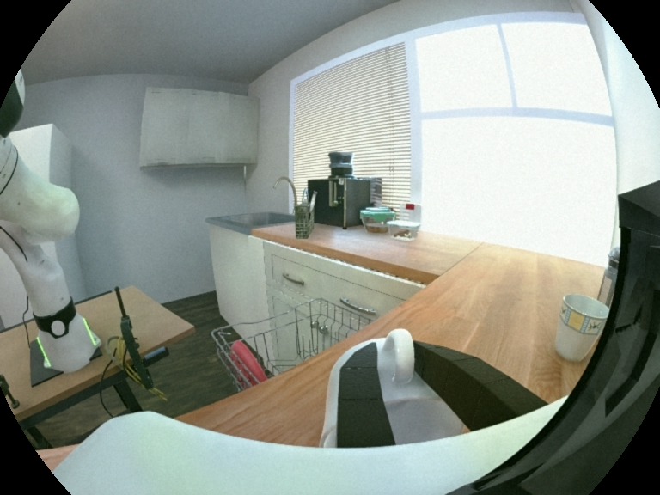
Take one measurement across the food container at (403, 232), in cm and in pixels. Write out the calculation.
Actual size ≈ 12.5 cm
Opposite edges: (389, 230), (418, 230)
Size in the image = 418 - 389 = 29 px
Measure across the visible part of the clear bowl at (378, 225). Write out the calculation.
Actual size ≈ 12.1 cm
Opposite edges: (378, 207), (378, 234)
Size in the image = 234 - 207 = 27 px
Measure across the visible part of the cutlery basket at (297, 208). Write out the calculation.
Actual size ≈ 21.7 cm
Opposite edges: (304, 189), (304, 238)
Size in the image = 238 - 189 = 49 px
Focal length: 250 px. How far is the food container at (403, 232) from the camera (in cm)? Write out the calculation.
Depth = focal length × actual size / size in the image = 250 × 12.5 / 29 = 107.8 cm
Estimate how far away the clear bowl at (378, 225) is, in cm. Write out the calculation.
Depth = focal length × actual size / size in the image = 250 × 12.1 / 27 = 112.0 cm
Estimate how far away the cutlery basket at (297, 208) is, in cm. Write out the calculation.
Depth = focal length × actual size / size in the image = 250 × 21.7 / 49 = 110.7 cm
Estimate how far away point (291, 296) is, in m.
1.036
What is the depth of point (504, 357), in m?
0.250
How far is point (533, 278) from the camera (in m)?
0.523
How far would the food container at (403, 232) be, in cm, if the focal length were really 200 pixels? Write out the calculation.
Depth = focal length × actual size / size in the image = 200 × 12.5 / 29 = 86.2 cm
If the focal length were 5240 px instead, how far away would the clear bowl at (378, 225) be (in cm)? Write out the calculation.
Depth = focal length × actual size / size in the image = 5240 × 12.1 / 27 = 2348.3 cm
